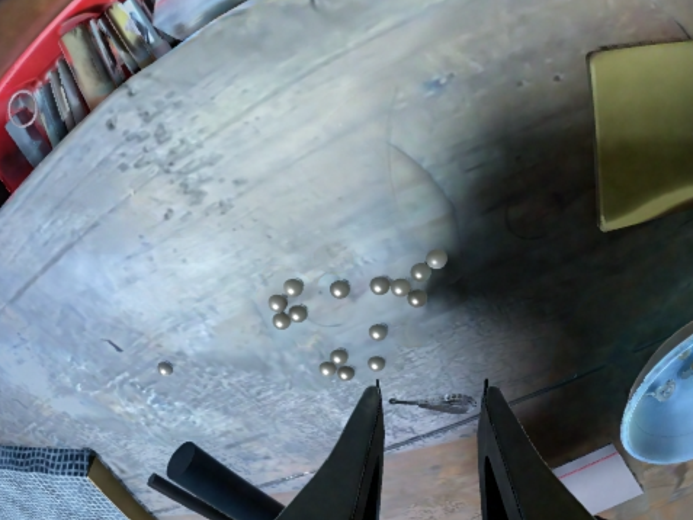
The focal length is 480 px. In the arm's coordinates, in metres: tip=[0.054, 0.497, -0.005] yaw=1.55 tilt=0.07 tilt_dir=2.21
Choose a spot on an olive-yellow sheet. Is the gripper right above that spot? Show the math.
Olive-yellow sheet: pixel (686, 109)
Spot straight below the gripper: (421, 314)
Gap right in the picture ≈ 0.078 m
Gap up in the picture ≈ 0.077 m
Picture right, in the arm's axes = (cos(yaw), sin(yaw)) = (cos(1.55), sin(1.55)) = (0.021, 1.000)
Picture up, in the arm's axes = (-sin(yaw), cos(yaw)) = (-1.000, 0.021)
Move = gap right × picture right + gap up × picture up = 0.078 × (0.021, 1.000) + 0.077 × (-1.000, 0.021) = (-0.075, 0.080) m
Target = tip + move = (0.054, 0.497) + (-0.075, 0.080) = (-0.021, 0.577) m
Distance to move = √((-0.075)² + 0.080²) = 0.110 m
Lined up (within 0.02 m)? 0.110 ≥ 0.02, so no
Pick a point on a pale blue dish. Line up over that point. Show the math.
Pale blue dish: pixel (677, 421)
Spot straight below the gripper: (421, 314)
Gap right in the picture ≈ 0.120 m
Gap up in the picture ≈ -0.060 m
Picture right, in the arm's axes = (cos(yaw), sin(yaw)) = (cos(1.55), sin(1.55)) = (0.021, 1.000)
Picture up, in the arm's axes = (-sin(yaw), cos(yaw)) = (-1.000, 0.021)
Move = gap right × picture right + gap up × picture up = 0.120 × (0.021, 1.000) + (-0.060) × (-1.000, 0.021) = (0.063, 0.119) m
Target = tip + move = (0.054, 0.497) + (0.063, 0.119) = (0.117, 0.616) m
Distance to move = √(0.063² + 0.119²) = 0.135 m
Lined up before the move (within 0.02 m)? 0.135 ≥ 0.02, so no
